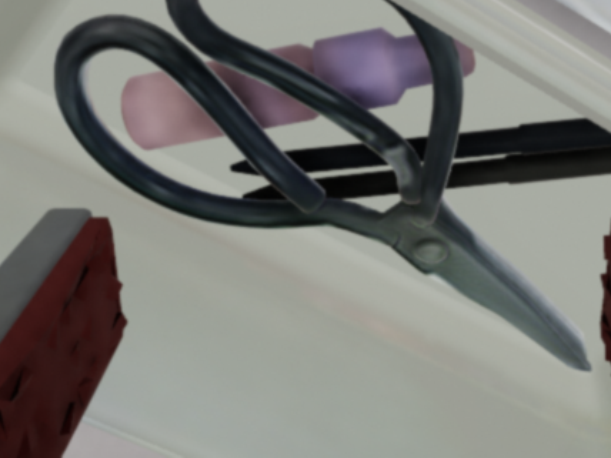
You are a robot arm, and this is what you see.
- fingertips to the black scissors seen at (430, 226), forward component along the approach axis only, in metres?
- roughly 0.182 metres
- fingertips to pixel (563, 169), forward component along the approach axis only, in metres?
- roughly 0.194 metres
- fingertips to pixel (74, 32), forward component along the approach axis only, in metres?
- roughly 0.158 metres
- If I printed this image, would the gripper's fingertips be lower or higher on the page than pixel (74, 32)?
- lower
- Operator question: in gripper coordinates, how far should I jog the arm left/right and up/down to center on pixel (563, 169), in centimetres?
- 5.9 centimetres to the right, 7.4 centimetres down
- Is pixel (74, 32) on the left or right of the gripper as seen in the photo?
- left
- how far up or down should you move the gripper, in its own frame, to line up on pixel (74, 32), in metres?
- 0.014 metres down
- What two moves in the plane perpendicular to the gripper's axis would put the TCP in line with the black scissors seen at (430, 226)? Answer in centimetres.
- 1.2 centimetres to the right, 9.0 centimetres down
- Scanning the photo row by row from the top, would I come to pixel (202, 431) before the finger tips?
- no
